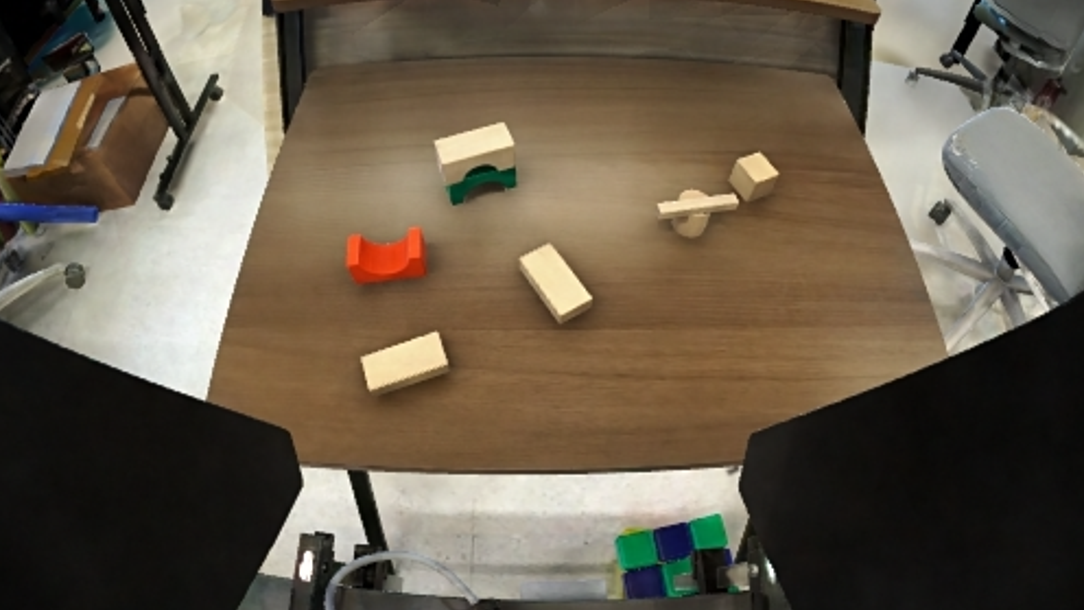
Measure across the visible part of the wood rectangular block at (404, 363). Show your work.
Physical size ≈ 6.0 cm
Edge pixels: (365, 377), (443, 351)
Size in pixels = √((443 − 365)² + (377 − 351)²) = 82 px
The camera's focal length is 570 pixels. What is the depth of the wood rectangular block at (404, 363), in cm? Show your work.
Depth = focal length × physical size ÷ size in pixels = 570 × 6.0 ÷ 82 = 41.7 cm
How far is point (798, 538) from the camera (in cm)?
6.5
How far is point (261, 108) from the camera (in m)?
1.599
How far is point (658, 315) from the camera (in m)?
0.434
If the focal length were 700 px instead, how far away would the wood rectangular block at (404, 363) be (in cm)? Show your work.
Depth = focal length × physical size ÷ size in pixels = 700 × 6.0 ÷ 82 = 51.2 cm
